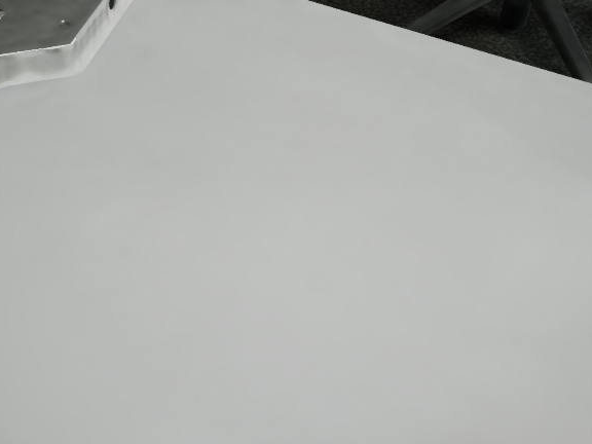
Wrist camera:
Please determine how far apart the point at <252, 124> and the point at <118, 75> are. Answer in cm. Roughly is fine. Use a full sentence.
Between the point at <252, 124> and the point at <118, 75>, the distance is 10 centimetres.
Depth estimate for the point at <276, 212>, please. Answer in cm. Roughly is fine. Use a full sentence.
The depth of the point at <276, 212> is 42 centimetres.
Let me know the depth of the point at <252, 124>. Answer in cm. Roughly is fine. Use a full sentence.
The point at <252, 124> sits 47 centimetres from the camera.
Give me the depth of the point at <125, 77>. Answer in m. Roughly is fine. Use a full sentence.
The estimated depth of the point at <125, 77> from the camera is 0.50 metres.
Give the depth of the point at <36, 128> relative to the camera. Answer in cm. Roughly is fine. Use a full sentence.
The point at <36, 128> appears at a camera distance of 46 centimetres.
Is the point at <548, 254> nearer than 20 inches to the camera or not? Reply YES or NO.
YES
